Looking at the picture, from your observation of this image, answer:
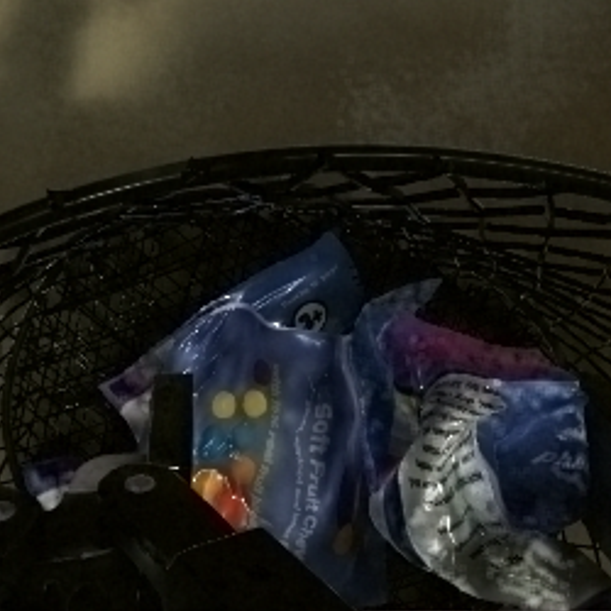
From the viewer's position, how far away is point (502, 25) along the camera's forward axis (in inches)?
7.84

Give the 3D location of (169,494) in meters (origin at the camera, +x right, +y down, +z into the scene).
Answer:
(-0.018, 0.025, 0.113)

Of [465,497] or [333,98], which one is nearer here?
[465,497]

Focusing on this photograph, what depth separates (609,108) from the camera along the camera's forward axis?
0.21m

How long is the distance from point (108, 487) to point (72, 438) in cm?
11.4

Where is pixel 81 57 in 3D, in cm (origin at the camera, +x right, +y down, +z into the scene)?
(-5.1, -5.6, 19.2)

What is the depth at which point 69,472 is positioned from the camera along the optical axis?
0.21 m

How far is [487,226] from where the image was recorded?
133mm

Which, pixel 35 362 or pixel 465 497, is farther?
pixel 35 362

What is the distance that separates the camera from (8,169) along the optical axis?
19.8cm

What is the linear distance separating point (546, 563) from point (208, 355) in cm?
8.0

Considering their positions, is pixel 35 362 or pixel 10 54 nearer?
pixel 10 54

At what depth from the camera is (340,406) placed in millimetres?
186

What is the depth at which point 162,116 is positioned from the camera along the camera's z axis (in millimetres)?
198

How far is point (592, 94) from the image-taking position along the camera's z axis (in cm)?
20.6

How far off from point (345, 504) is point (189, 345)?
49 millimetres

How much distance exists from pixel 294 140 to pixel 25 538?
12.3cm
